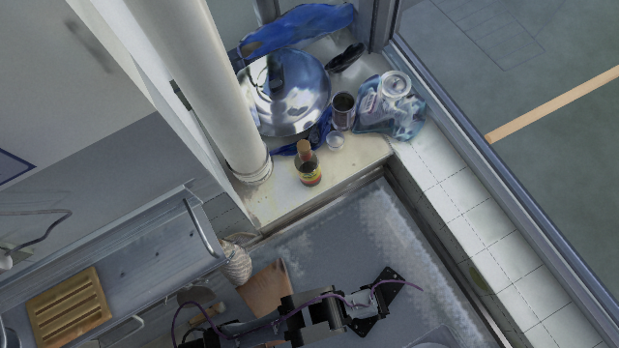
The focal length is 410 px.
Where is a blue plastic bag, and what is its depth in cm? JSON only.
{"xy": [279, 36], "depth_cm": 111.5}
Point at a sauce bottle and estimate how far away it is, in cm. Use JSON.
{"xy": [310, 164], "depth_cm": 95.6}
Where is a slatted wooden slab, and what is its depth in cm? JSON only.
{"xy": [60, 311], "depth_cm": 69.5}
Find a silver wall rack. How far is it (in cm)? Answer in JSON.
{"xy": [186, 246], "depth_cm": 72.6}
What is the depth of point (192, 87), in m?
0.676
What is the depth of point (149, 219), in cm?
70.2
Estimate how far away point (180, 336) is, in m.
1.148
